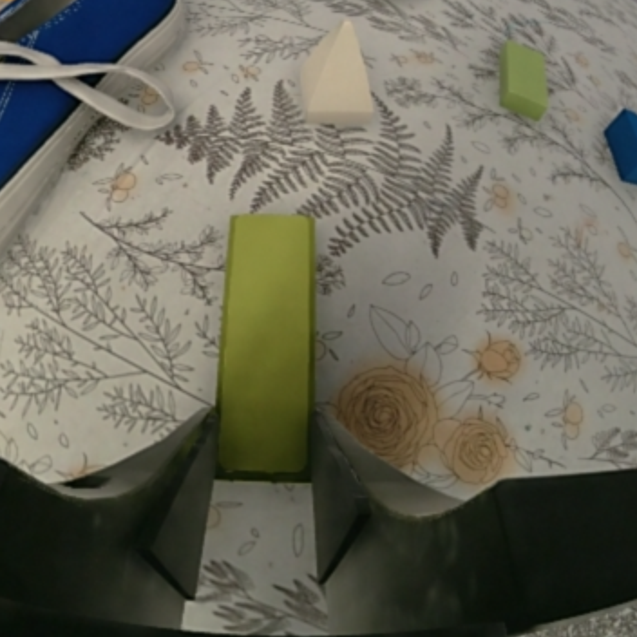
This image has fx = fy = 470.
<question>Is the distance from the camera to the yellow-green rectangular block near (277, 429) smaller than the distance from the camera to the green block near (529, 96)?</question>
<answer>Yes</answer>
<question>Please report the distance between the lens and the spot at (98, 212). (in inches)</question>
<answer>7.5 inches</answer>
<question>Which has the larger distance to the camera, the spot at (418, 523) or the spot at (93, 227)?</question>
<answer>The spot at (93, 227)</answer>
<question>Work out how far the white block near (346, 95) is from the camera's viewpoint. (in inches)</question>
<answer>7.8 inches</answer>
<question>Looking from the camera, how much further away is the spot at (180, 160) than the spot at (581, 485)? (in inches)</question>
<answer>6.6 inches</answer>
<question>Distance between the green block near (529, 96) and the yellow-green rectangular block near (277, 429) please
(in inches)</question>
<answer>8.5 inches</answer>
